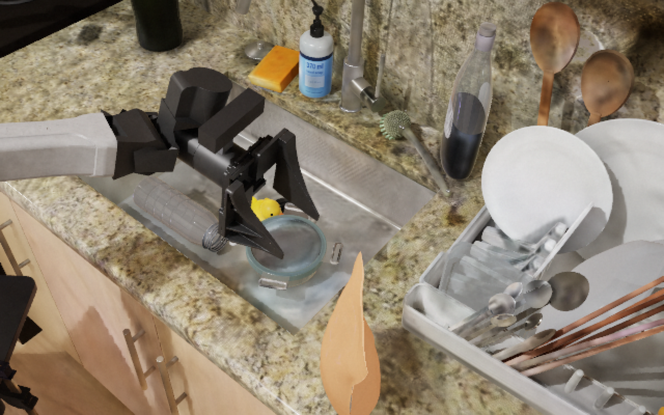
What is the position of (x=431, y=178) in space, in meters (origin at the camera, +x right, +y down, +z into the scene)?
(0.175, -0.050, 1.179)

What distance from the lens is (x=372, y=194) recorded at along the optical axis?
4.256 feet

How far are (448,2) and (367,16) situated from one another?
7.07 inches

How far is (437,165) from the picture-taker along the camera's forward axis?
120.3cm

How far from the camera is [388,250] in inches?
41.80

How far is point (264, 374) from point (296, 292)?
29.9 centimetres

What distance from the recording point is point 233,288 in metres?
1.189

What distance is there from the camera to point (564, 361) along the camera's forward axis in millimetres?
761

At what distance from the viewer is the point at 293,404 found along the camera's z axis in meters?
0.875

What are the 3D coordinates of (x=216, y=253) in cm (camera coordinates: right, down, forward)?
(-21.5, 8.6, 124.3)

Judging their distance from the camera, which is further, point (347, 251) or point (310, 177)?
point (310, 177)

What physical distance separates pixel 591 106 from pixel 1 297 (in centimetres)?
97.5

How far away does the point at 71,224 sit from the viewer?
1.070m

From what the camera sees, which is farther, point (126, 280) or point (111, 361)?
point (111, 361)

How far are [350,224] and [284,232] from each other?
154 millimetres

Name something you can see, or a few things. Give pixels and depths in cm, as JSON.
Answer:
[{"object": "green dish brush", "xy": [393, 118], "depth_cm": 120.6}, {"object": "orange sheet", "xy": [350, 369], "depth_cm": 76.0}, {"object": "wooden spoon", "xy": [561, 21], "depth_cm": 91.8}, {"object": "clear bottle", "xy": [463, 109], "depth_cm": 106.7}]

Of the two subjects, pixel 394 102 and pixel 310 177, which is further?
pixel 310 177

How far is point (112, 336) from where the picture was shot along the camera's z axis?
135.1 centimetres
